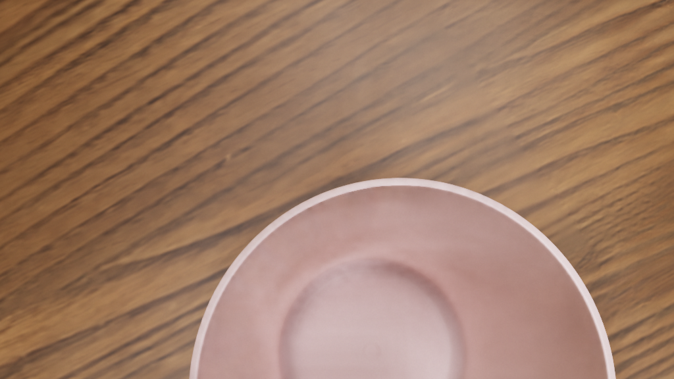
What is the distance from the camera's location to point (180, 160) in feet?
0.699

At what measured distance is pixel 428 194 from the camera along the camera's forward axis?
132mm

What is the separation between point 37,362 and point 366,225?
0.369ft

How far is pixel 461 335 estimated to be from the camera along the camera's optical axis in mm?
201

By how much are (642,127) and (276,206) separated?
117 millimetres

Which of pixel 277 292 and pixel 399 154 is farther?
pixel 399 154

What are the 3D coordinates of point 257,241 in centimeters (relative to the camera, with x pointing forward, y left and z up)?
(12.5, 1.4, -0.9)

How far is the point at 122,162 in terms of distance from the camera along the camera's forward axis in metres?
0.213

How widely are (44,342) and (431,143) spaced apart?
13.0cm

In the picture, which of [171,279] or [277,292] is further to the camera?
[171,279]

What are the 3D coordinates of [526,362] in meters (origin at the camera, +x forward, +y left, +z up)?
(0.159, -0.043, -0.040)

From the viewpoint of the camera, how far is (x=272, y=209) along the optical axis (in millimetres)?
212

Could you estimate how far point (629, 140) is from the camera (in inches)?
8.55

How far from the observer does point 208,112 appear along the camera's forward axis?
0.216 metres

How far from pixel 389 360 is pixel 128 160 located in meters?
0.099

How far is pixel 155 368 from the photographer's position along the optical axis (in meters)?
0.204

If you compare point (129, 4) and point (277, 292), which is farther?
point (129, 4)

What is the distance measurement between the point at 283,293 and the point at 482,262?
0.173 ft

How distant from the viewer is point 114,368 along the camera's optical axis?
0.204 metres

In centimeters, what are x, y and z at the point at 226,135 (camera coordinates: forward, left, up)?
(21.5, 3.4, 1.7)

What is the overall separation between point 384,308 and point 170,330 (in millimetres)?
64
